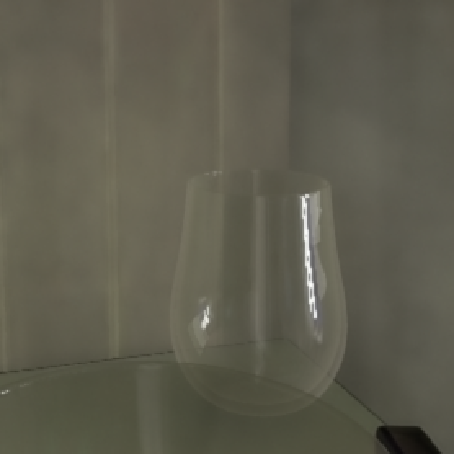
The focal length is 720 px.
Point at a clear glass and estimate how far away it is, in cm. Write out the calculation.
Pixel: (222, 299)
Opposite edges: (176, 265), (344, 289)
Apparent span = √((344 - 176)² + (289 - 265)²) = 170 px
True span ≈ 8.2 cm
Distance = focal length × true span / apparent span = 720 × 8.2 / 170 = 34.7 cm
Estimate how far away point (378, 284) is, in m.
0.348
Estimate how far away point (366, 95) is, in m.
0.351
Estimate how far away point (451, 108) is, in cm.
29.2
